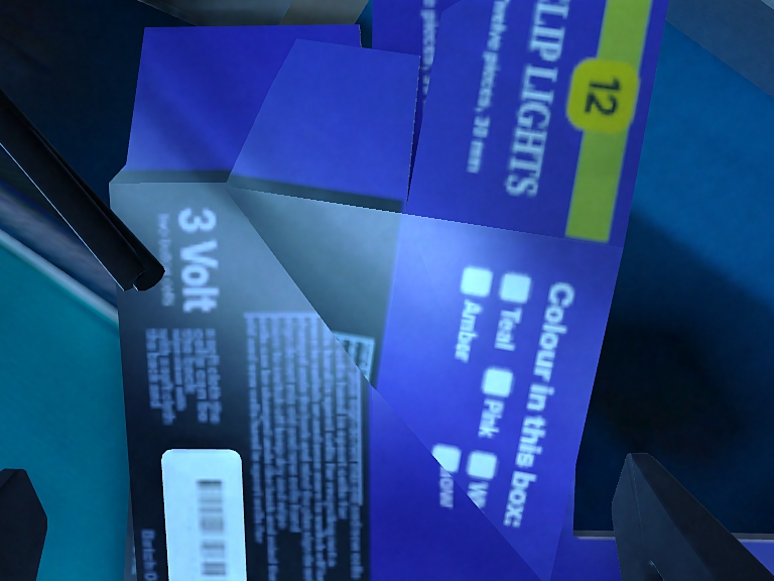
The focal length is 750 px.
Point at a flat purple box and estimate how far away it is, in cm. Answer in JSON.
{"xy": [502, 160], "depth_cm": 11.6}
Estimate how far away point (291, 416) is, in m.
0.126
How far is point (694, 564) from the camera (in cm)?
8.6
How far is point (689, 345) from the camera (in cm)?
88.8
